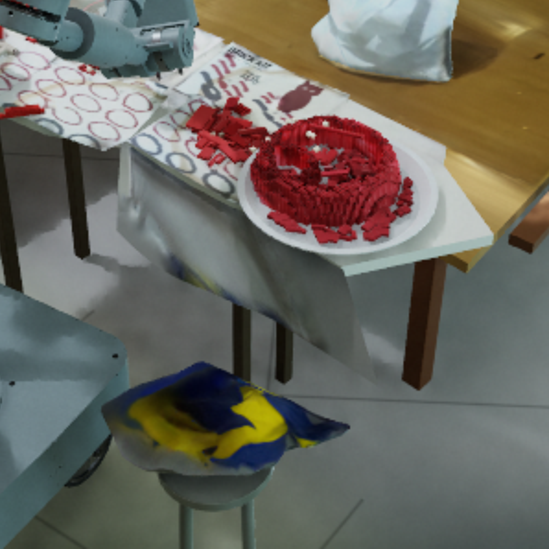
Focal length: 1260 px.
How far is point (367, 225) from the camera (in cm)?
220.0
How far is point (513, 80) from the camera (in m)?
3.236
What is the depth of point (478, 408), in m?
2.965
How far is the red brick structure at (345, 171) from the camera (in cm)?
226.6
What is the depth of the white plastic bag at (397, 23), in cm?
326.1
